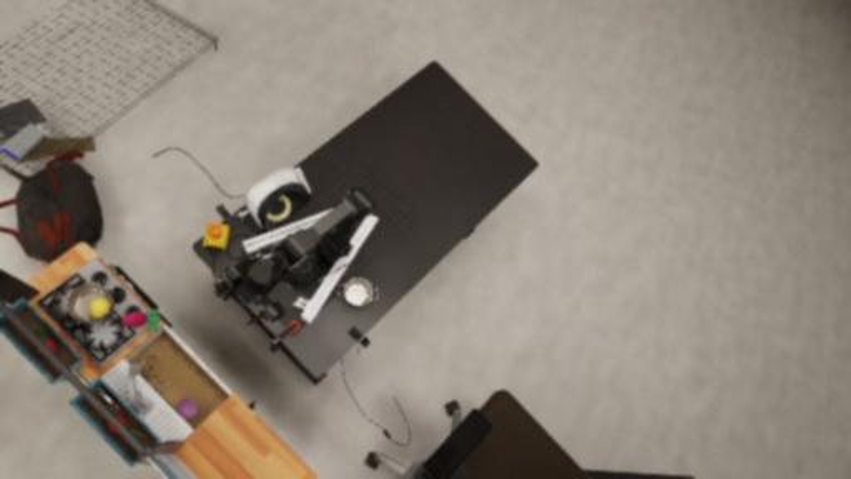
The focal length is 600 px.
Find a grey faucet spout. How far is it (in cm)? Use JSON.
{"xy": [133, 395], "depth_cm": 172.7}
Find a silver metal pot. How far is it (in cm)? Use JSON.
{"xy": [82, 306], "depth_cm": 192.7}
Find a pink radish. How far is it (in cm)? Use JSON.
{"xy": [137, 318], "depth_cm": 192.8}
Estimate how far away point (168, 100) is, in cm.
286.4
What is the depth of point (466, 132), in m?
2.374
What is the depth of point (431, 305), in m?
2.868
